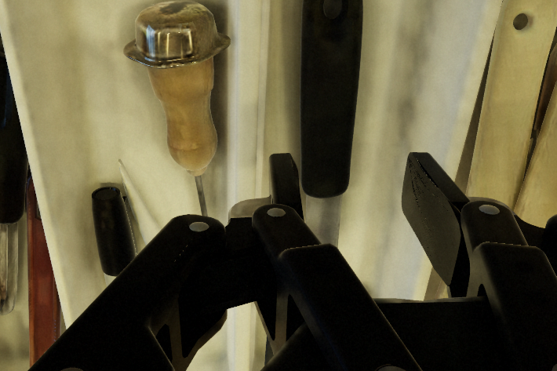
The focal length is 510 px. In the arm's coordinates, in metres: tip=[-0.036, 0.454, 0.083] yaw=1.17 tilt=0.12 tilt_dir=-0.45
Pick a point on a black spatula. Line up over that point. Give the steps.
Black spatula: pixel (337, 83)
Going straight down, the gripper lands at: (317, 93)
Offset right in the image ≈ 0.010 m
Offset up in the image ≈ 0.005 m
Image right, in the arm's axes = (cos(yaw), sin(yaw)) = (cos(1.17), sin(1.17)) = (0.390, 0.921)
Image up, in the arm's axes = (-sin(yaw), cos(yaw)) = (-0.921, 0.390)
Move = offset right × image right + offset up × image up = 0.010 × (0.390, 0.921) + 0.005 × (-0.921, 0.390) = (-0.001, 0.011) m
Goal = tip + move = (-0.036, 0.454) + (-0.001, 0.011) = (-0.037, 0.465) m
Length of the move = √((-0.001)² + 0.011²) = 0.011 m
Lined up before moving (within 0.02 m)? 0.011 < 0.02, so yes
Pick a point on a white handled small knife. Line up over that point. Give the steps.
White handled small knife: pixel (144, 220)
Going straight down, the gripper lands at: (317, 93)
Offset right in the image ≈ -0.093 m
Offset up in the image ≈ -0.082 m
Image right, in the arm's axes = (cos(yaw), sin(yaw)) = (cos(1.17), sin(1.17)) = (0.390, 0.921)
Image up, in the arm's axes = (-sin(yaw), cos(yaw)) = (-0.921, 0.390)
Move = offset right × image right + offset up × image up = -0.093 × (0.390, 0.921) + (-0.082) × (-0.921, 0.390) = (0.039, -0.118) m
Goal = tip + move = (-0.036, 0.454) + (0.039, -0.118) = (0.003, 0.336) m
Length of the move = √(0.039² + (-0.118)²) = 0.124 m
Lined up before moving (within 0.02 m)? 0.124 ≥ 0.02, so no
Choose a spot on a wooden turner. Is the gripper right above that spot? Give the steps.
Wooden turner: pixel (509, 67)
Going straight down, the gripper lands at: (317, 93)
Offset right in the image ≈ 0.092 m
Offset up in the image ≈ 0.009 m
Image right, in the arm's axes = (cos(yaw), sin(yaw)) = (cos(1.17), sin(1.17)) = (0.390, 0.921)
Image up, in the arm's axes = (-sin(yaw), cos(yaw)) = (-0.921, 0.390)
Move = offset right × image right + offset up × image up = 0.092 × (0.390, 0.921) + 0.009 × (-0.921, 0.390) = (0.028, 0.088) m
Goal = tip + move = (-0.036, 0.454) + (0.028, 0.088) = (-0.008, 0.542) m
Length of the move = √(0.028² + 0.088²) = 0.092 m
Lined up (within 0.02 m)? 0.092 ≥ 0.02, so no
